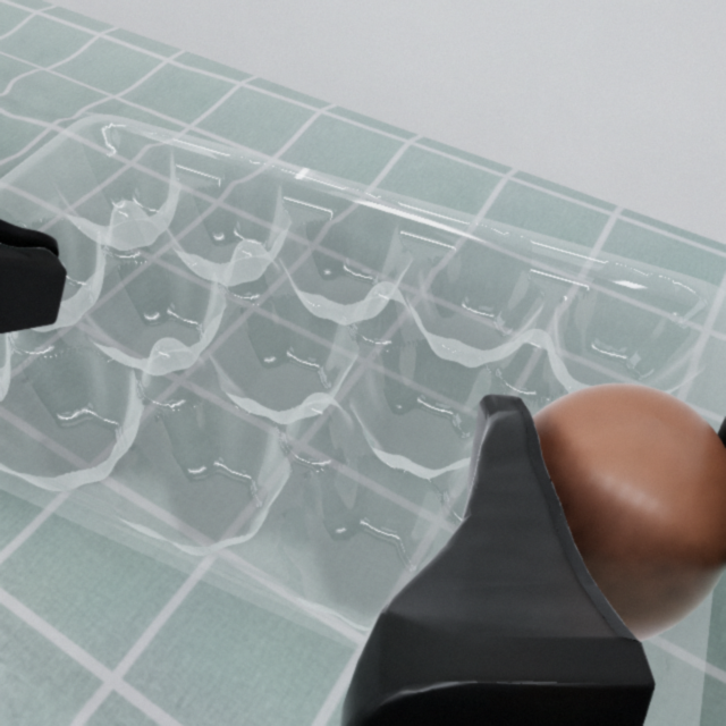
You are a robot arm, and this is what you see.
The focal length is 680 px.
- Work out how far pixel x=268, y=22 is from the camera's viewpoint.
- It's roughly 32.2 cm from the lens.
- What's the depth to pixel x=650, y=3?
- 23.2 cm or so.
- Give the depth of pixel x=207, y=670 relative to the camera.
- About 16.6 cm from the camera.
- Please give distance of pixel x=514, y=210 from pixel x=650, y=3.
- The distance is about 8.4 cm.
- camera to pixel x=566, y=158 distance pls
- I'd estimate 28.6 cm.
